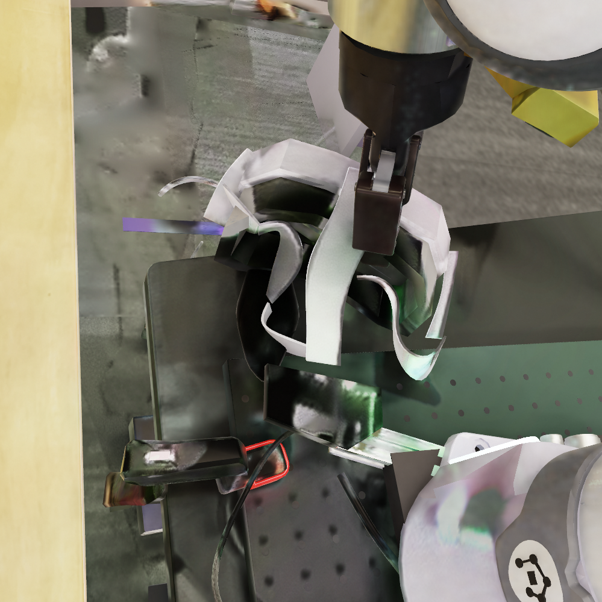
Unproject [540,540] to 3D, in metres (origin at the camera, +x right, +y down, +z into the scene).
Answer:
(0.115, 0.115, 0.288)

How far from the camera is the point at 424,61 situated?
0.997ft

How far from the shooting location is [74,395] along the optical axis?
0.407m

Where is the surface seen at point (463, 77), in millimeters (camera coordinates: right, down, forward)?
(88, -122, 327)

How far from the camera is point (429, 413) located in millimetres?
474

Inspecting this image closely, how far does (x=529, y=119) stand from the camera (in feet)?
0.955

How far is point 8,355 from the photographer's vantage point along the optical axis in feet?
1.323

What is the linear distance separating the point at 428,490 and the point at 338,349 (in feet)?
0.377

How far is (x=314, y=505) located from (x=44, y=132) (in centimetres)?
36.0

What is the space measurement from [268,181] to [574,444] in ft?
0.910

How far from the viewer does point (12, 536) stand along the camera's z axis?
0.361 m

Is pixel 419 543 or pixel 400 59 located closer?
pixel 400 59

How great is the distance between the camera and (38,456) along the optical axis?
0.384 metres

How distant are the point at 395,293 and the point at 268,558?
0.201 m

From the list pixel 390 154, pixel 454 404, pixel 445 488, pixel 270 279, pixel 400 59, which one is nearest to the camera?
pixel 400 59

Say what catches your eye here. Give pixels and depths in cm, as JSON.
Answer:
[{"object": "white strapped gear", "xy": [269, 190], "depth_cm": 41.4}]

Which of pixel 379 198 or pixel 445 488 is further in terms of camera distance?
pixel 445 488

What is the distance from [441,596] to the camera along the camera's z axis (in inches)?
13.78
